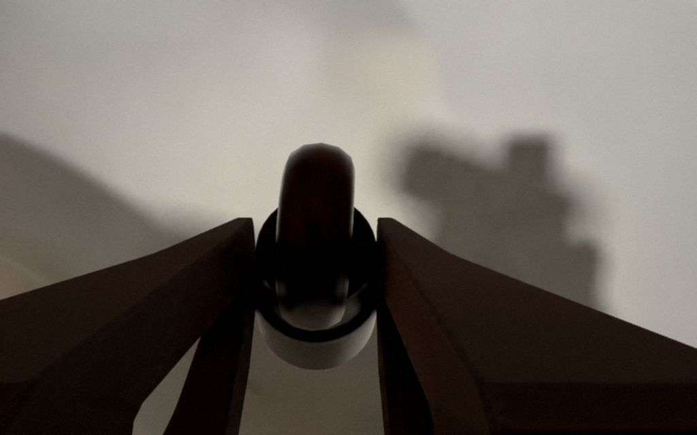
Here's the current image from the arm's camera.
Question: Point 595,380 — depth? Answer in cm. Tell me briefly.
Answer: Relative to the camera, point 595,380 sits at a depth of 4.1 centimetres.

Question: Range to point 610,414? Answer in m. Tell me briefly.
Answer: Seen from the camera, point 610,414 lies at a depth of 0.039 metres.

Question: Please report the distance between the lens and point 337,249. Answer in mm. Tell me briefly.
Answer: Looking through the camera, point 337,249 is about 84 millimetres away.

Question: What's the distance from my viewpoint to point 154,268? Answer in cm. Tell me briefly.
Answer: Seen from the camera, point 154,268 lies at a depth of 7.3 centimetres.

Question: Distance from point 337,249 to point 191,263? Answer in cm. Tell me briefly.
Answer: The distance separating point 191,263 and point 337,249 is roughly 1.9 centimetres.

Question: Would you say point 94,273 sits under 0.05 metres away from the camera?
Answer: No.

